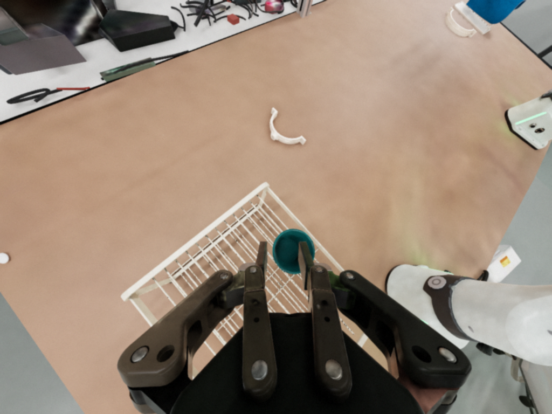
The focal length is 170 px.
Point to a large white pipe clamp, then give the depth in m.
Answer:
[453,25], 0.870 m

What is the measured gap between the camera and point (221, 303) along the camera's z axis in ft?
0.35

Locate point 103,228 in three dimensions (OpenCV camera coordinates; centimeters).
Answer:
(-39.6, 4.9, 38.0)

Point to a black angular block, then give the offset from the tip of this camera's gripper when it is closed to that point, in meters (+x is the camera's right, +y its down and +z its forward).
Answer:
(129,29), offset (-0.434, -0.560, 0.325)

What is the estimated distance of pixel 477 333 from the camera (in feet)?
0.96

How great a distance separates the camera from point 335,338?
0.217ft

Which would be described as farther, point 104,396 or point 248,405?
point 104,396

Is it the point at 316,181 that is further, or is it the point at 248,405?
the point at 316,181

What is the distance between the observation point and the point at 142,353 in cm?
6.4

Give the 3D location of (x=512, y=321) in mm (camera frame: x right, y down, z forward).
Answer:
(359, 174, 252)

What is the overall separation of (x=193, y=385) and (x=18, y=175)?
0.65 metres

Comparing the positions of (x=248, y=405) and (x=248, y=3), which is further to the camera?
(x=248, y=3)

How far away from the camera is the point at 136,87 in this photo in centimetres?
48.0

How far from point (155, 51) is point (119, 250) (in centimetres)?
60.9

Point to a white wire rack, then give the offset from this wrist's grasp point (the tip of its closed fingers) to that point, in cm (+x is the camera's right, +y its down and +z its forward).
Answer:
(142,307), offset (-19.3, 9.8, 7.2)

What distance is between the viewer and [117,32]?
0.47 metres

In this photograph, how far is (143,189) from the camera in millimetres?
416

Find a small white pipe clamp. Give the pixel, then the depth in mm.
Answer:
(282,139), 509 mm

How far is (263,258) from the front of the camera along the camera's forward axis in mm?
129

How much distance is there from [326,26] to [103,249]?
3.628 feet

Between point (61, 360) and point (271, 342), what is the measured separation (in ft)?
1.75
